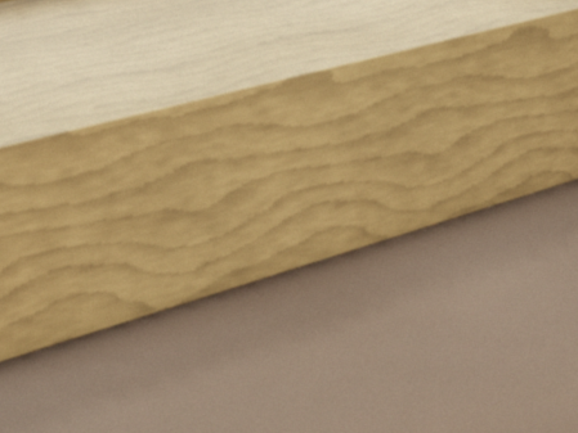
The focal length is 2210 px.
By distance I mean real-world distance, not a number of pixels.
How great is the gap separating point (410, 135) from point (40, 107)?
11.5 cm

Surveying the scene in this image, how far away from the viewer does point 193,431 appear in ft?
1.177

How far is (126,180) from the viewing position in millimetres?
394

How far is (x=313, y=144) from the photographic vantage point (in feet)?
1.394

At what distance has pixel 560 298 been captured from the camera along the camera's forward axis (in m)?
0.417

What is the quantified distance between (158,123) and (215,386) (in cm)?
5.1

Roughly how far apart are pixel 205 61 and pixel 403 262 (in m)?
0.145

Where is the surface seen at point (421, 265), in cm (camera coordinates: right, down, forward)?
(2.6, 1.0, 43.4)

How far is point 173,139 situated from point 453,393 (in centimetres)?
7.1

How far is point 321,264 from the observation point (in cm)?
43.4

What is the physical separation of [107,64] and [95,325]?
17.3 cm

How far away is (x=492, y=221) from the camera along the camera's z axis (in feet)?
1.507

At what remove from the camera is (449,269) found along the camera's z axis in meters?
0.432

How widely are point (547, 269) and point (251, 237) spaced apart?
2.34 inches

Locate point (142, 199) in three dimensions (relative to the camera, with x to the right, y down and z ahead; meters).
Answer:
(-0.026, -0.003, 0.398)

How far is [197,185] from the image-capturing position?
40.6 centimetres

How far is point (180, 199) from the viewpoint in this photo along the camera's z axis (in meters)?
0.404

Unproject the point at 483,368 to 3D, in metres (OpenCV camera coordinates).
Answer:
(0.034, 0.026, 0.384)
